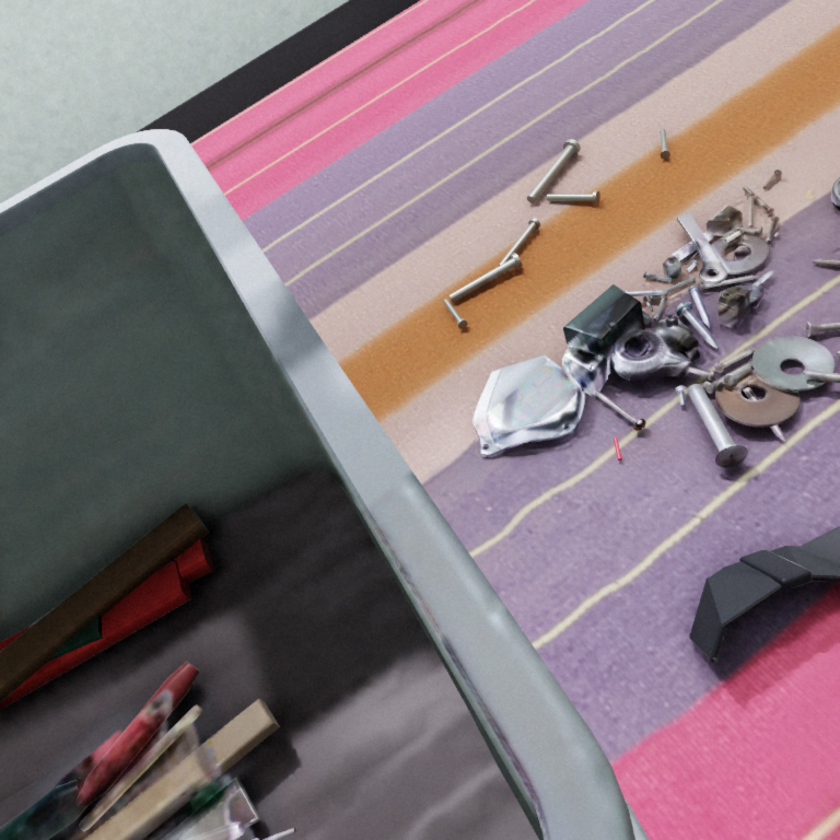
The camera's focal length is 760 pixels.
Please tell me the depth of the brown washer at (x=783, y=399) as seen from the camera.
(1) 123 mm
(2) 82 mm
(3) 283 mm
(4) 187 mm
(3)
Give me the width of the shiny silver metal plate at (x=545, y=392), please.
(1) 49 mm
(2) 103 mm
(1)
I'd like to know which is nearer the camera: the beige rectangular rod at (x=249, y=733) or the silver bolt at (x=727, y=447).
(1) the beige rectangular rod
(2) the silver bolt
(1)
